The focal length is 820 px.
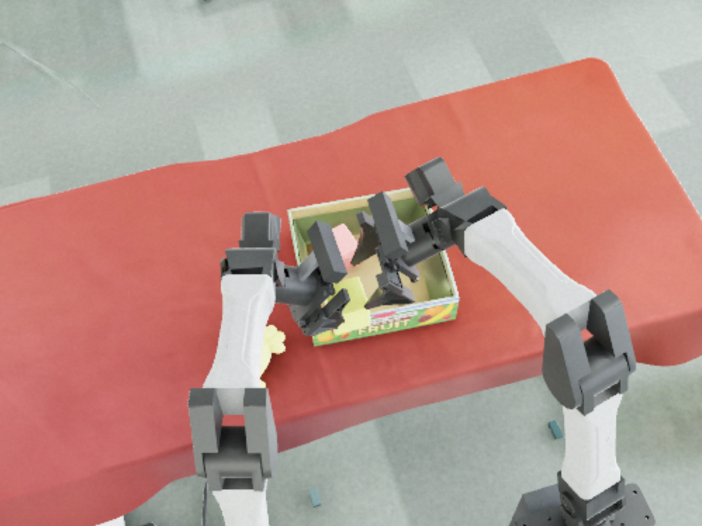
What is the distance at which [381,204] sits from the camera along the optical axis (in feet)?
3.689

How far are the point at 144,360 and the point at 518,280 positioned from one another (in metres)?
0.725

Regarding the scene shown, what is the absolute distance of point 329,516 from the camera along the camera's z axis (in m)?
2.015

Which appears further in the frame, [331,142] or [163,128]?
[163,128]

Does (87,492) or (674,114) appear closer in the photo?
(87,492)

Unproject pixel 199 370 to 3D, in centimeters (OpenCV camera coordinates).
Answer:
(-26.4, 18.7, 141.1)

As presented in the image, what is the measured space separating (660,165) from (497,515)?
92.8 centimetres

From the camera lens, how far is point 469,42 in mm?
2879

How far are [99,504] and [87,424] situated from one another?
13.8cm

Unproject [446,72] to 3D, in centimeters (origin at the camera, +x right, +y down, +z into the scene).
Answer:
(32.1, -64.2, 281.0)

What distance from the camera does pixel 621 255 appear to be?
1.495 m

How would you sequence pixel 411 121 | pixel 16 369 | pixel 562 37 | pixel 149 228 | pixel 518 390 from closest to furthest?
1. pixel 16 369
2. pixel 149 228
3. pixel 411 121
4. pixel 518 390
5. pixel 562 37

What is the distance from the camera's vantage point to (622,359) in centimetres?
97.3

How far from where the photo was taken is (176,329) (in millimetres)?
1458

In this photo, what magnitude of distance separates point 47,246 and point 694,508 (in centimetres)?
160.2

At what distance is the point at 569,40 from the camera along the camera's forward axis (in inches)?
112.60

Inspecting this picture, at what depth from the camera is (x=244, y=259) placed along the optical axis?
108.0cm

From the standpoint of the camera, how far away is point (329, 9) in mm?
3011

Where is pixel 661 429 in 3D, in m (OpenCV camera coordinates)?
(0.789, 0.424, 2.098)

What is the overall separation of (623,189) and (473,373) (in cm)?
48.1

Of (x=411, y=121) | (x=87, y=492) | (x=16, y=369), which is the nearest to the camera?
(x=87, y=492)

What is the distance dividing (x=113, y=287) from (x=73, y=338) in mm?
119

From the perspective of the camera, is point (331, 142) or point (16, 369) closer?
point (16, 369)
